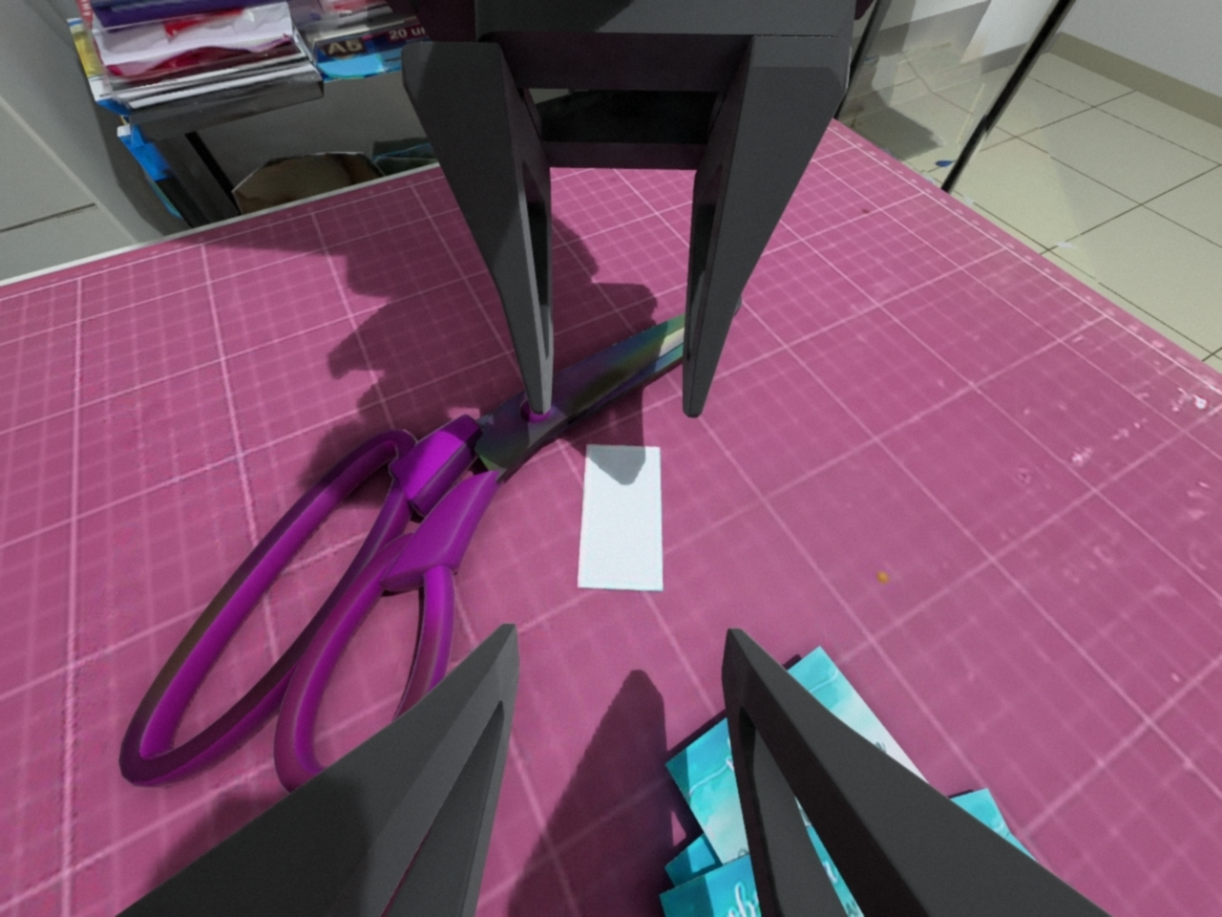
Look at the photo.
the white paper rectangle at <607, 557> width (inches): 1.0
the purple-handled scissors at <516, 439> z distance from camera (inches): 6.3
